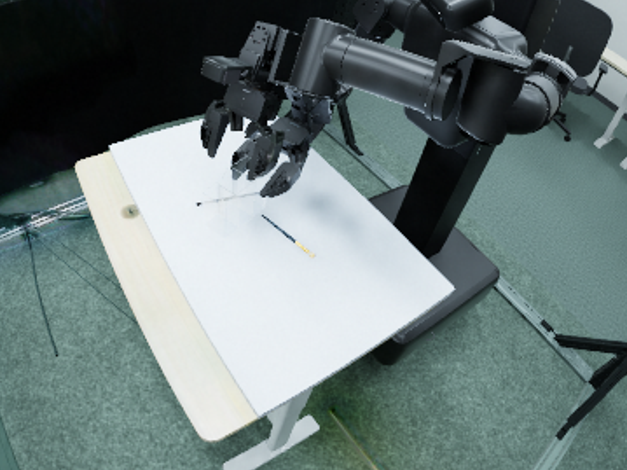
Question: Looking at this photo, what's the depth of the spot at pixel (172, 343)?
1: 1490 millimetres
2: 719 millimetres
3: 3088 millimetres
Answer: 2

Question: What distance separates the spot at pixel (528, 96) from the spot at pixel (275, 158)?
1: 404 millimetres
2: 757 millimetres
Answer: 1

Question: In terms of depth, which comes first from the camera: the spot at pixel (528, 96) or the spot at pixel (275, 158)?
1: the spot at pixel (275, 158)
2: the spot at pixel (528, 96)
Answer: 2

